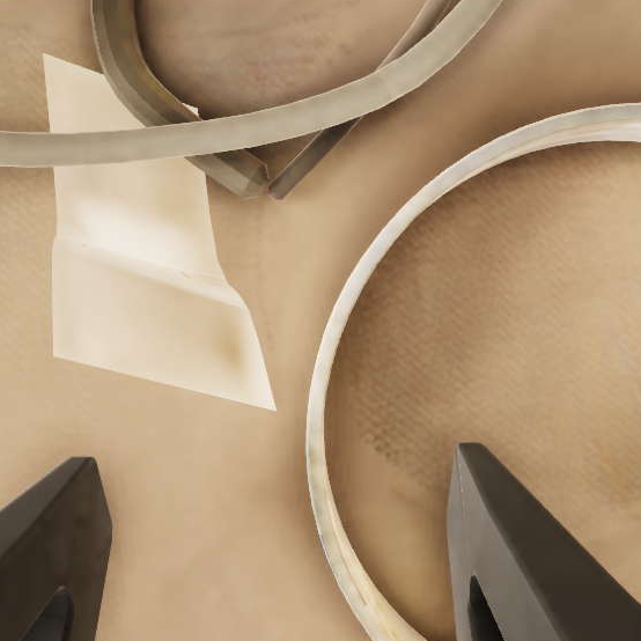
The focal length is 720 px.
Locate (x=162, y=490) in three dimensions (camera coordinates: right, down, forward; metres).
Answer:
(-0.023, 0.025, 0.104)

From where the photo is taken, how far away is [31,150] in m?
0.08

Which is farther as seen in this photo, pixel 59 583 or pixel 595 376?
pixel 595 376

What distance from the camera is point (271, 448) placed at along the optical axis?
0.10m

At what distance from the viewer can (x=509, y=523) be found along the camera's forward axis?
6.4cm

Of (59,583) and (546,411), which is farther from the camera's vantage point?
(546,411)

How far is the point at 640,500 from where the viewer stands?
0.338 feet

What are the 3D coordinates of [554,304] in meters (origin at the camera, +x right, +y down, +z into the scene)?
(0.033, -0.002, 0.102)

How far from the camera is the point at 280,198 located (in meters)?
0.10

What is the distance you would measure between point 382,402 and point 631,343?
0.120ft

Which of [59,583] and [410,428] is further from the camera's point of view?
[410,428]

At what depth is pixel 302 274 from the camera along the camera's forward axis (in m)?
0.10

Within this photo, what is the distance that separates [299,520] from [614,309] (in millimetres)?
55

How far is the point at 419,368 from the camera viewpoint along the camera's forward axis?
10.3 cm

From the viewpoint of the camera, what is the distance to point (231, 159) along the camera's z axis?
9.6cm

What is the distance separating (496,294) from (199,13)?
0.06 meters
